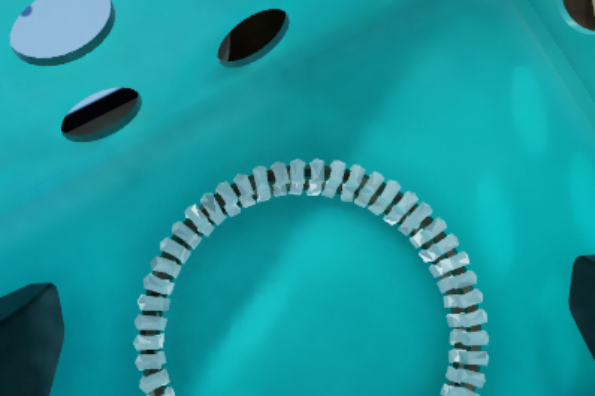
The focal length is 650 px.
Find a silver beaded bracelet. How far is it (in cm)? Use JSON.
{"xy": [467, 302], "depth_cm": 11.9}
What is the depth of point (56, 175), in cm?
12.6
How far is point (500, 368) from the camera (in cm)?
12.9
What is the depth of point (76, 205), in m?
0.129
